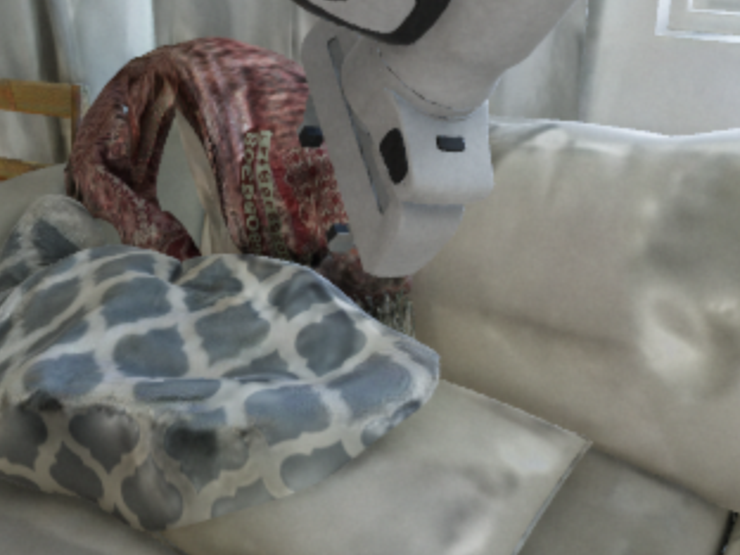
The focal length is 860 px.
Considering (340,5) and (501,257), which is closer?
(340,5)

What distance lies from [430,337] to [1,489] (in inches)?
20.69

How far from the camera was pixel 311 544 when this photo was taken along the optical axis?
0.83m

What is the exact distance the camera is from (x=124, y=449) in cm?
87.3

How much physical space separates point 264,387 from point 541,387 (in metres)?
0.35

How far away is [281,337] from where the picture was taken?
961 millimetres

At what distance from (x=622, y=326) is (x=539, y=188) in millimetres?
173

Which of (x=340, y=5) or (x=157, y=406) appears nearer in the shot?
(x=340, y=5)

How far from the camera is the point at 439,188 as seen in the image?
514 millimetres

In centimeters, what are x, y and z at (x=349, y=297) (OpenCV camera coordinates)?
(-2.6, 2.3, 108.8)

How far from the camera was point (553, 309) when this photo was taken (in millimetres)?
994

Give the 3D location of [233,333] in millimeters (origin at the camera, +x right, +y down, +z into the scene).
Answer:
(-151, 60, 962)

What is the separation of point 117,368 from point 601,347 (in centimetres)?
52.3

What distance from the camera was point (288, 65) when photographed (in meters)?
1.21

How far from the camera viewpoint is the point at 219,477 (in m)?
0.86

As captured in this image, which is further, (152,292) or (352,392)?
(152,292)

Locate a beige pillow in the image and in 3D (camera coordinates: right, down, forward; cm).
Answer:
(435,504), at (6.1, 21.3, 86.3)

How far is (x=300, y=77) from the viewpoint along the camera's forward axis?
1188 millimetres
